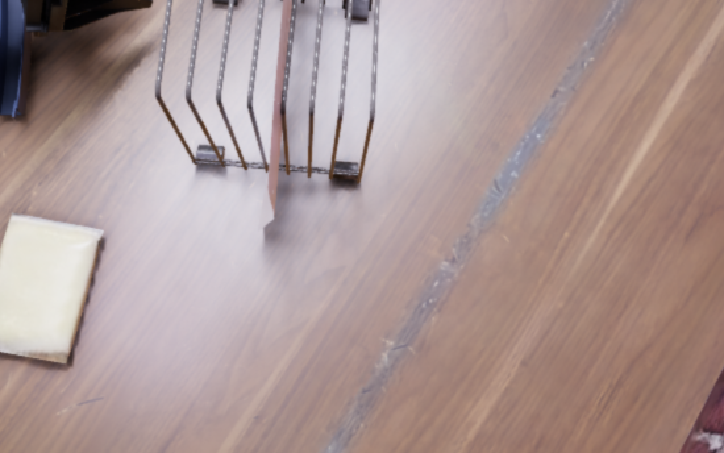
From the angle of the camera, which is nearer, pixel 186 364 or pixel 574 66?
pixel 186 364

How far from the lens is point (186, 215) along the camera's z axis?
0.69m

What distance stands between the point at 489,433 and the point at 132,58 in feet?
1.54

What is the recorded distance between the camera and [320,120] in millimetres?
711

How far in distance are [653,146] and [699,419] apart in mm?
263

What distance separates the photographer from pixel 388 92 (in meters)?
0.72

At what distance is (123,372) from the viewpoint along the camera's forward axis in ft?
2.17

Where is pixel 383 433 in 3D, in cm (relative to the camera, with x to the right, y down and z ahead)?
(1.9, 18.0, 66.9)

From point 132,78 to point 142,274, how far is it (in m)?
0.18

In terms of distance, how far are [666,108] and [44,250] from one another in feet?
1.94

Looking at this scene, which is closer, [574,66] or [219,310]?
[219,310]

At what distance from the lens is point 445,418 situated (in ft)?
2.21

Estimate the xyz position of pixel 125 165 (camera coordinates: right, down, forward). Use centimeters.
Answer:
(-21.0, -5.5, 68.9)

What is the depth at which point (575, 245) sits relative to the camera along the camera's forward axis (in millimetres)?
710

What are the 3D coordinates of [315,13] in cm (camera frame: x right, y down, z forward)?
(-4.5, -20.5, 72.8)

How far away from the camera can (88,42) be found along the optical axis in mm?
705

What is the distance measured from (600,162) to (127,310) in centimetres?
45.7

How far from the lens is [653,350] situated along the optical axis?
2.295ft

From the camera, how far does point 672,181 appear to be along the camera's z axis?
72.9cm

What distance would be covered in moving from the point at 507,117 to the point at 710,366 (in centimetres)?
30.3
